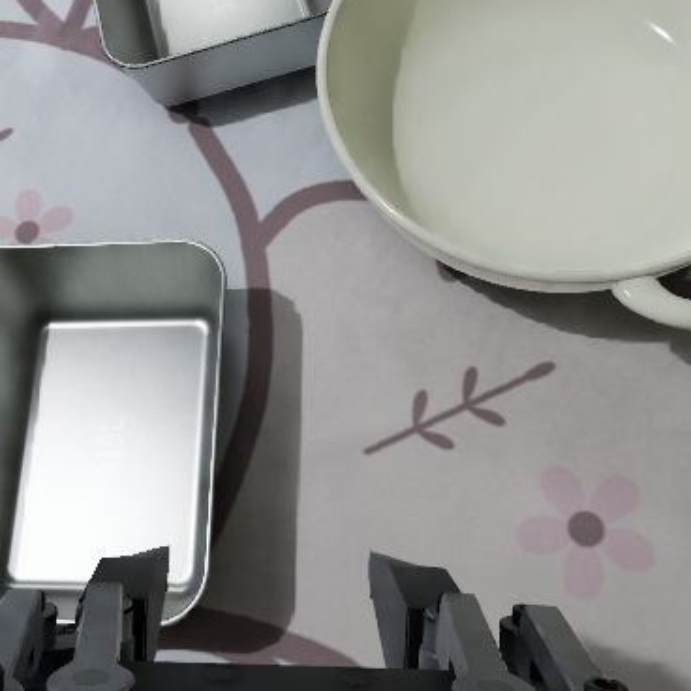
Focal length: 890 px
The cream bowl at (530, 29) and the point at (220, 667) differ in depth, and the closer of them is the point at (220, 667).
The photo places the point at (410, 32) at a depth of 15in.
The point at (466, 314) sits 14in from the camera.
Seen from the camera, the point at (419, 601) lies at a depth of 7in.
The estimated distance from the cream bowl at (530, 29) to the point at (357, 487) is 8in.
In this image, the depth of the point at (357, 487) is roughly 13in.
